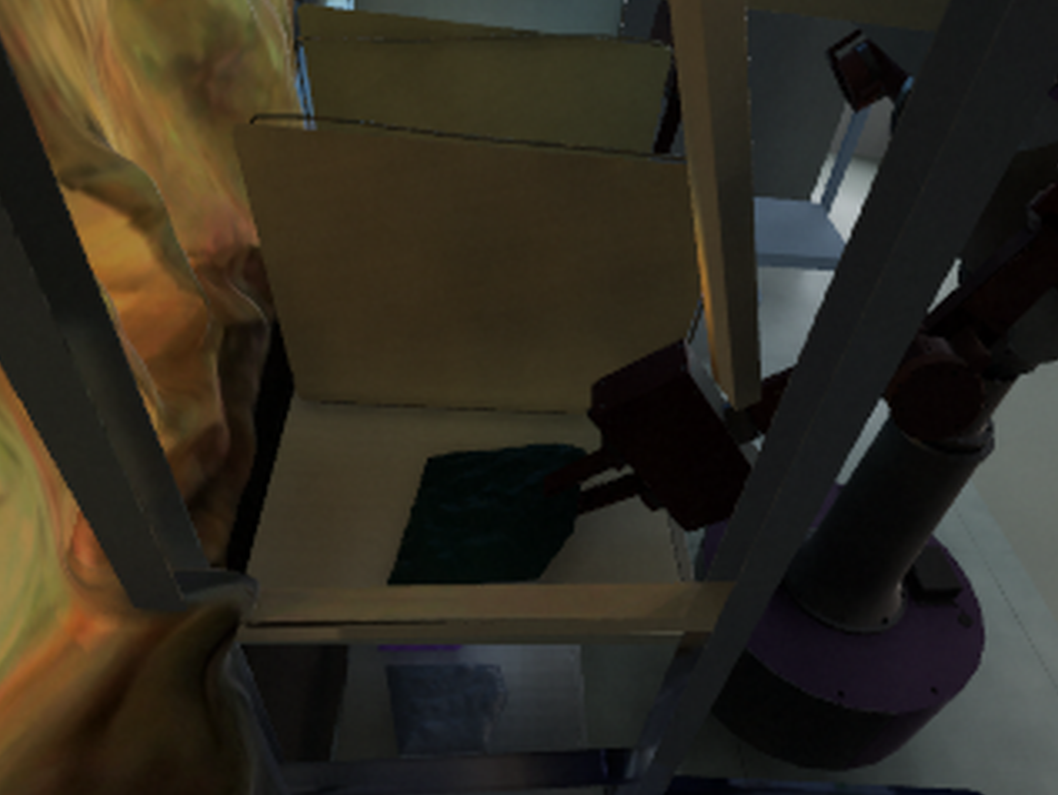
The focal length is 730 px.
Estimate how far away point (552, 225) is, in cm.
60.8
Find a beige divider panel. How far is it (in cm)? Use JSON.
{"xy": [495, 292], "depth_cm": 66.0}
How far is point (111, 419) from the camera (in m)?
0.389
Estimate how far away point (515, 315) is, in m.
0.683
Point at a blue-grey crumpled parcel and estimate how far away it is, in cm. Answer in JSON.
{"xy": [458, 713], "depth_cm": 111.5}
